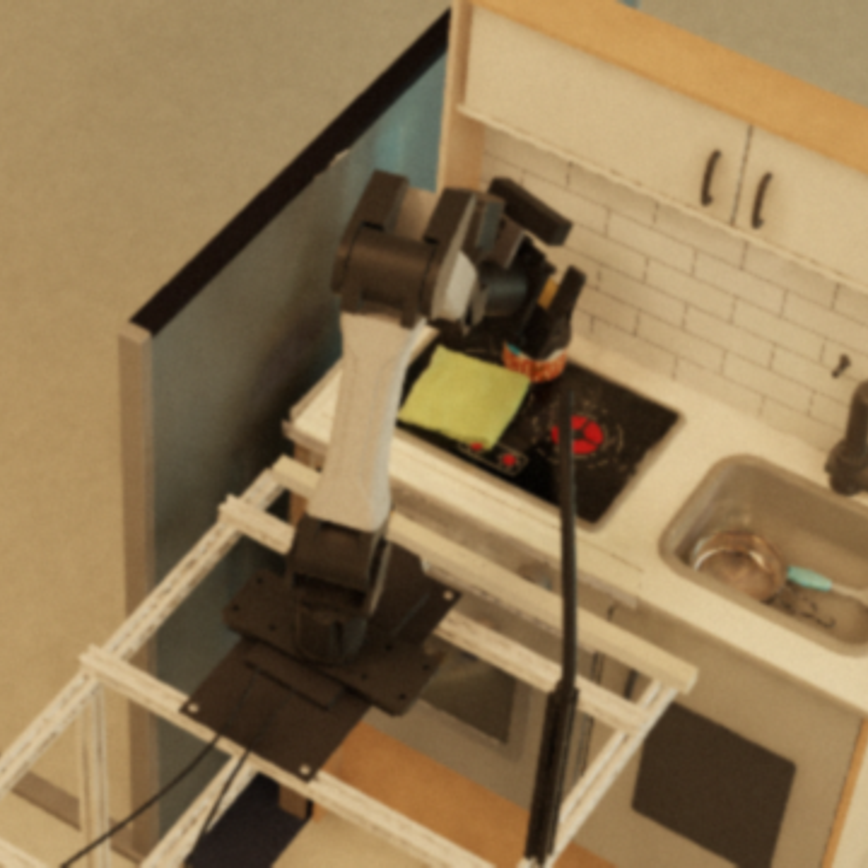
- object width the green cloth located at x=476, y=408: 0.11 m
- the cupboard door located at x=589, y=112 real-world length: 0.29 m
